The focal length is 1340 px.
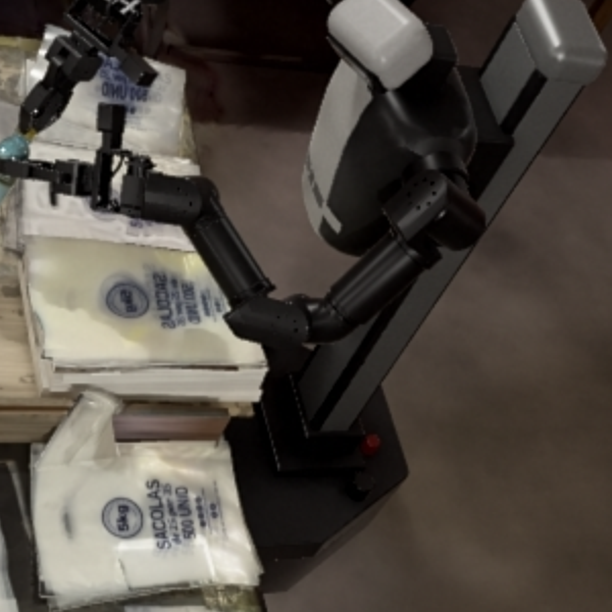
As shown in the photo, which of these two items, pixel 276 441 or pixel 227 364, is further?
pixel 276 441

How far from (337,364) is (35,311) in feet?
2.458

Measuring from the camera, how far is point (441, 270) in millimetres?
2515

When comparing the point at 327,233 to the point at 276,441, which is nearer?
the point at 327,233

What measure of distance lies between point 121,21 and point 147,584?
0.893 meters

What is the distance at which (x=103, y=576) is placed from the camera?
6.931ft

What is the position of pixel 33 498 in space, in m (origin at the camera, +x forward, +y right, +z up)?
(2.149, -0.437, -0.309)

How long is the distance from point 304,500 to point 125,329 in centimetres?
79.7

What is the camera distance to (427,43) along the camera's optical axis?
2.060 metres

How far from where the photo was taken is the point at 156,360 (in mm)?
2261

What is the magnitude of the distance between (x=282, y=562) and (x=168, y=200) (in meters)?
1.077

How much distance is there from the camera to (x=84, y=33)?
2196 mm

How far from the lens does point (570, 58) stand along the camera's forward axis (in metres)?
2.124

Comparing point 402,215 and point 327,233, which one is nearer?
point 402,215

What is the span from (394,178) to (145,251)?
51.0 centimetres

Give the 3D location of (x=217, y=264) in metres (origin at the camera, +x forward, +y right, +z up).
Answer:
(2.167, -0.142, 0.066)

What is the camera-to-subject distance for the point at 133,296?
2.349 meters

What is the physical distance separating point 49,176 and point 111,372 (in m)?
0.330

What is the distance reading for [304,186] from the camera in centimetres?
238.8

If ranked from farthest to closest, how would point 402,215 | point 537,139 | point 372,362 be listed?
point 372,362 → point 537,139 → point 402,215

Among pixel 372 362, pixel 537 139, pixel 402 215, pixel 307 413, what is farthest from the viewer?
pixel 307 413

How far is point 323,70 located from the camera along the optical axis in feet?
13.508

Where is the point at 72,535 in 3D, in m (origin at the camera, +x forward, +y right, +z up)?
(2.142, -0.375, -0.368)
